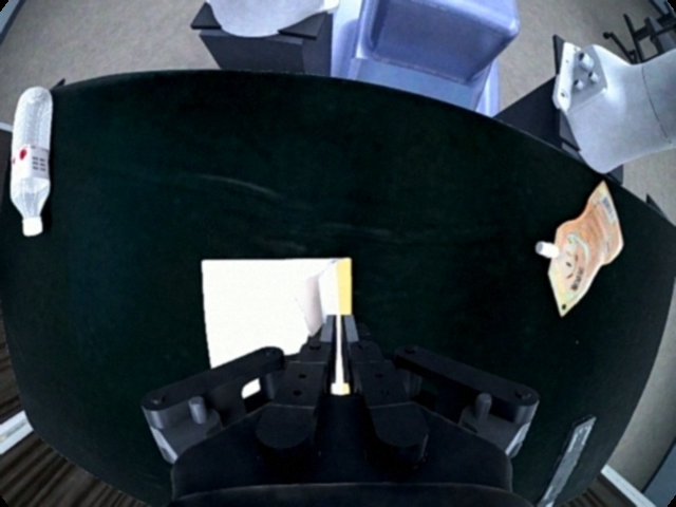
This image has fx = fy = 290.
the point at column 96, row 412 camera distance = 29 centimeters.
farther from viewpoint the dark grey rectangular slab located at column 566, row 462 vs the orange spout pouch located at column 592, row 231 = The dark grey rectangular slab.
the clear plastic bottle located at column 29, row 174 z distance from camera = 21 centimeters.
closest to lens, the point at column 417, row 466 or the point at column 66, row 257 = The point at column 417, row 466.
the point at column 467, row 129 distance from lens = 28 centimeters.
the point at column 386, row 235 camera depth = 28 centimeters.
sensor-to-point at column 568, row 316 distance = 30 centimeters.
the point at column 316, row 232 depth from viewpoint = 28 centimeters.
